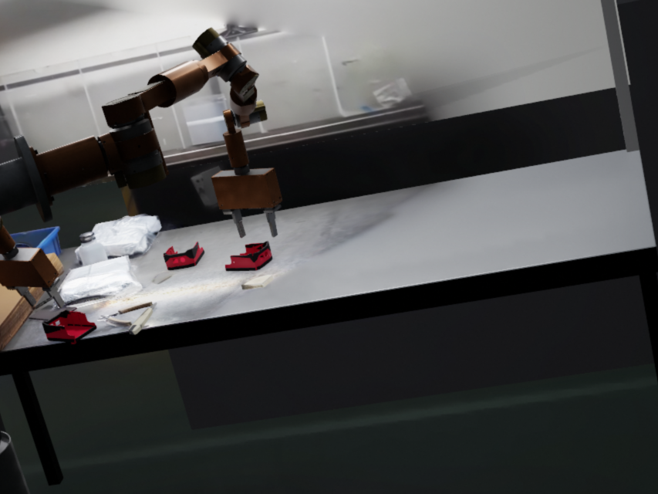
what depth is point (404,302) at 3.17 meters.
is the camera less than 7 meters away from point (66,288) Yes.
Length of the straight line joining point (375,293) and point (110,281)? 0.75 meters.
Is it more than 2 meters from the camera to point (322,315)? Yes.
